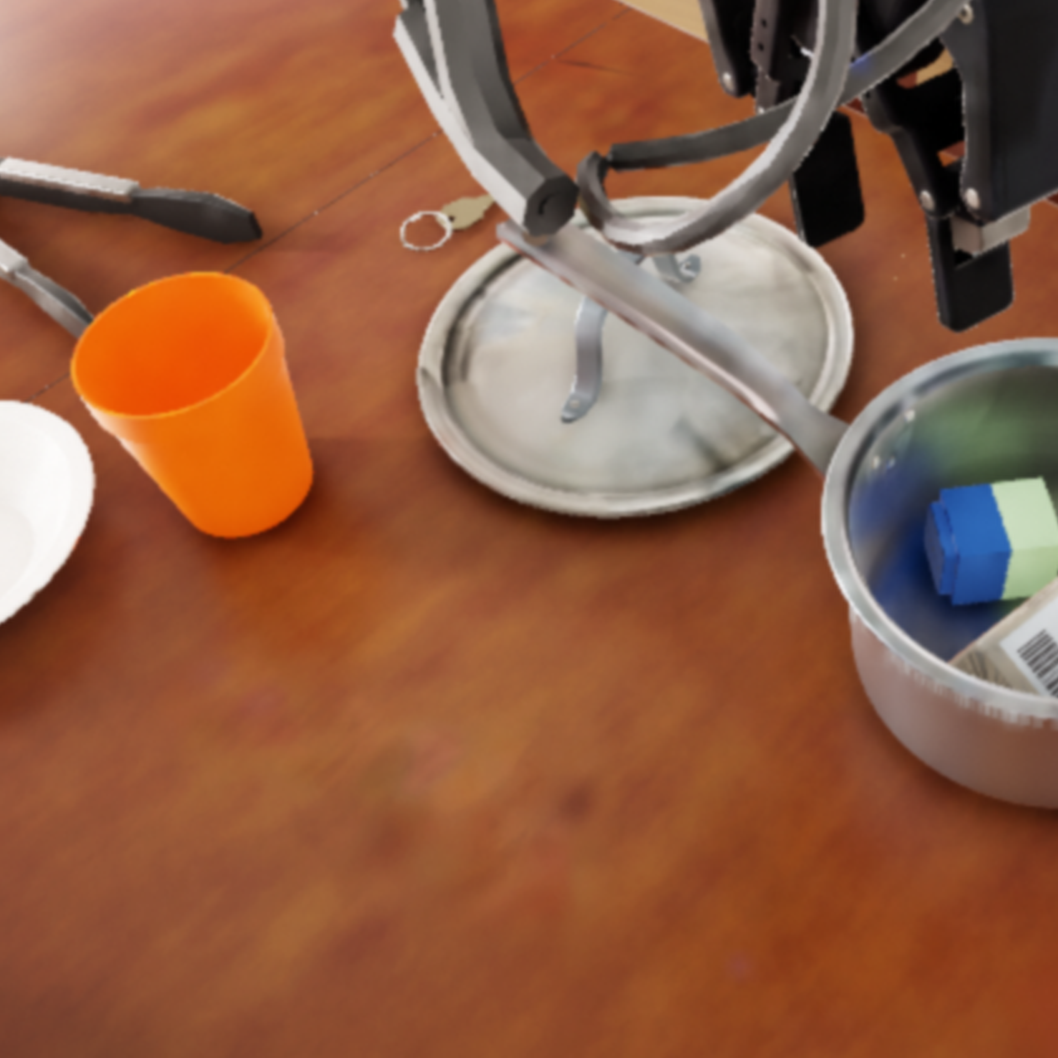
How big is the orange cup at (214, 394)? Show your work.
True size ≈ 10.9 cm
Endpoints: (123, 296), (307, 494)
Apparent size = sqrt((307 - 123)^2 + (494 - 296)^2) = 270 px
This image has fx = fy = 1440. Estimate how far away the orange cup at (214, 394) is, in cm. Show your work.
Depth = focal length * true size / apparent size = 1440 * 10.9 / 270 = 58.1 cm
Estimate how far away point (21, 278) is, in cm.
69.9
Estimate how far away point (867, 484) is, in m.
0.509
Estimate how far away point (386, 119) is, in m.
0.789
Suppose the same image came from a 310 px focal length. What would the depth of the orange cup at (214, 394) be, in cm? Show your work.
Depth = focal length * true size / apparent size = 310 * 10.9 / 270 = 12.5 cm
